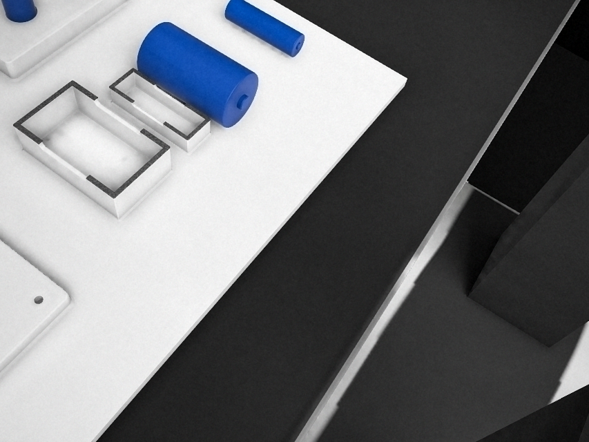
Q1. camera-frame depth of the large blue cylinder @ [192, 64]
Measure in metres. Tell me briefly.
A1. About 0.311 m from the camera.

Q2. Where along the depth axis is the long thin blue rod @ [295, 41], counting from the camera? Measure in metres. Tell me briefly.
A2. I'd estimate 0.355 m.

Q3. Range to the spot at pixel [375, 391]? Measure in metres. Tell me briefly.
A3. Depth: 0.864 m.

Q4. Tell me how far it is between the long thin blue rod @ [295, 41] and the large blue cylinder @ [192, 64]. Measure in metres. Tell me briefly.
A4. roughly 0.073 m

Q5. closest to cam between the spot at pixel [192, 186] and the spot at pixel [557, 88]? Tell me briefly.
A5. The spot at pixel [192, 186], I think.

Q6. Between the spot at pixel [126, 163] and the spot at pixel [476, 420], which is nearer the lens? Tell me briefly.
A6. That would be the spot at pixel [126, 163].

